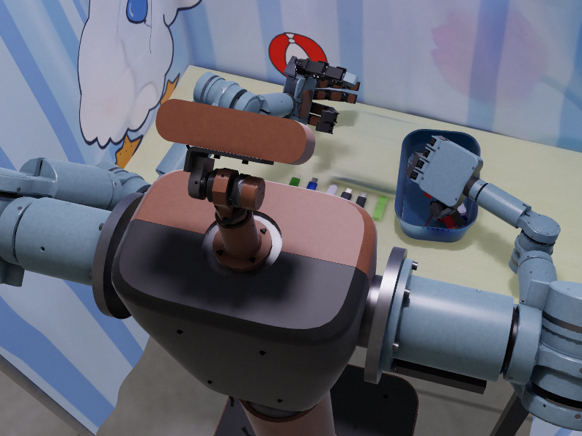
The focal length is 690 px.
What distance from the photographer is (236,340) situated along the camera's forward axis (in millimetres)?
761

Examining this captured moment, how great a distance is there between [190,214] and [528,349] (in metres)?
0.412

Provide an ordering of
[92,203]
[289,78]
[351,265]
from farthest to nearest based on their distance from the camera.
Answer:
[289,78]
[92,203]
[351,265]

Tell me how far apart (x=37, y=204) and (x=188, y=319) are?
297mm

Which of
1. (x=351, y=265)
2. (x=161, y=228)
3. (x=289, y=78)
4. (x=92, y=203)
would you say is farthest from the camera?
(x=289, y=78)

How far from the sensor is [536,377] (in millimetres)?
764

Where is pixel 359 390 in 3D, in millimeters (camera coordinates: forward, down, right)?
(1706, 432, 172)

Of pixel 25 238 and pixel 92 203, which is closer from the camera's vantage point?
pixel 25 238

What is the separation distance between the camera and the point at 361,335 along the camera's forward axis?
2.609 ft

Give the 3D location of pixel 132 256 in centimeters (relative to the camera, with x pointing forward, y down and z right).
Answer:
(78.4, 4.3, -18.1)

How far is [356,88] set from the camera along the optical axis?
1.496m

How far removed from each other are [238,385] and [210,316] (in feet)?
0.696

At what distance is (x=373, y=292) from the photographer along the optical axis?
794 mm

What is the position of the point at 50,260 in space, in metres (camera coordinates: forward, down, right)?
(0.881, 0.054, -0.307)

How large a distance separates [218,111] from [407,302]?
0.994 ft

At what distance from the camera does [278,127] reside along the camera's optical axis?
0.656 m

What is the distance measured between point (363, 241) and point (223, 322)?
0.587ft

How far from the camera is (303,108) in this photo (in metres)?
1.393

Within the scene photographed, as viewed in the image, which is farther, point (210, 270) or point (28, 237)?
point (28, 237)

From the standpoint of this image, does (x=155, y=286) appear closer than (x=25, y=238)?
Yes

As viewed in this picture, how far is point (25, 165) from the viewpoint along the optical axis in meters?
1.029

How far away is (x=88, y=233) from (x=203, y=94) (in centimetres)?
42.9

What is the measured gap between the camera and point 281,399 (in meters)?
0.914
